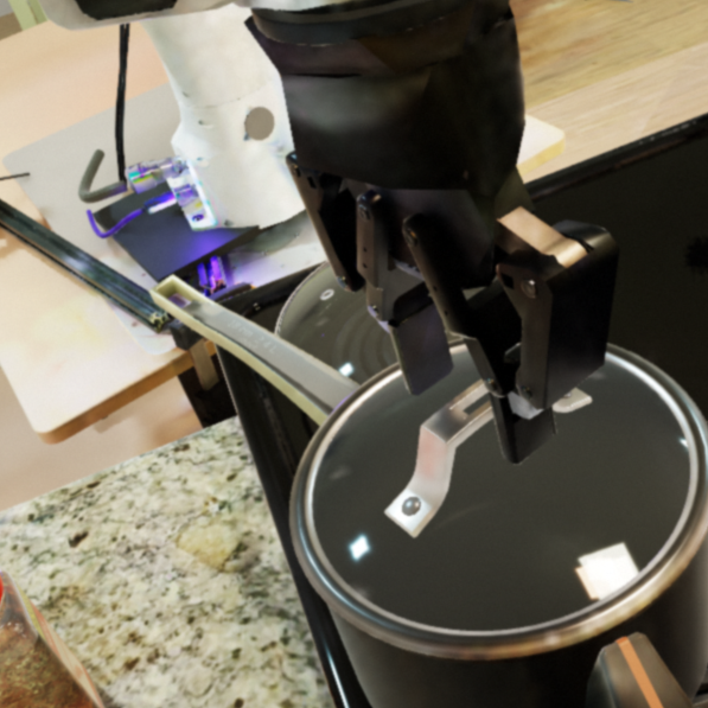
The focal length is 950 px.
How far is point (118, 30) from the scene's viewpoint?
5.843 feet

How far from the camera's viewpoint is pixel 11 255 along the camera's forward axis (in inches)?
48.11

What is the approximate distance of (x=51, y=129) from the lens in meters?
1.498

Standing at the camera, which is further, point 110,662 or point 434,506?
point 110,662

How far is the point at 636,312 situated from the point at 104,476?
408 mm

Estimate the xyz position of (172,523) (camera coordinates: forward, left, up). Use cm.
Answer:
(67.3, 12.7, -11.9)

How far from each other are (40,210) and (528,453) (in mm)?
1052

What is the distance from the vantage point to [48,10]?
0.259 meters

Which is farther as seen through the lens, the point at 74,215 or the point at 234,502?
the point at 74,215

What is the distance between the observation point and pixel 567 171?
0.780 m

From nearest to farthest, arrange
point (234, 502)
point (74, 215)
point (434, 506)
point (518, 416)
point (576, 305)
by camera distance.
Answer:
point (576, 305) → point (518, 416) → point (434, 506) → point (234, 502) → point (74, 215)

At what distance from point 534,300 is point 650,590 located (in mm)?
129

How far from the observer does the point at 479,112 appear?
10.39 inches

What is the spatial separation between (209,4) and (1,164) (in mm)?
1305

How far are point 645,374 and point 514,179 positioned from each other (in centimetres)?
16.6

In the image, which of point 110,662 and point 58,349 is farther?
point 58,349

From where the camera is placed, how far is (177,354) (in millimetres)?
977

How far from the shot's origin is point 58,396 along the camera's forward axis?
3.202 ft

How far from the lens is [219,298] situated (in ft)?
3.194

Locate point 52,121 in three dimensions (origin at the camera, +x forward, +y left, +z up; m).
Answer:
(1.522, 0.472, 0.364)

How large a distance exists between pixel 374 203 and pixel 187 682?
0.371 meters

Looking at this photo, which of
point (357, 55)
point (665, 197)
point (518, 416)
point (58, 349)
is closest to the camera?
point (357, 55)

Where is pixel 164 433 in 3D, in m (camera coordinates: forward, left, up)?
(2.089, 0.413, -0.173)
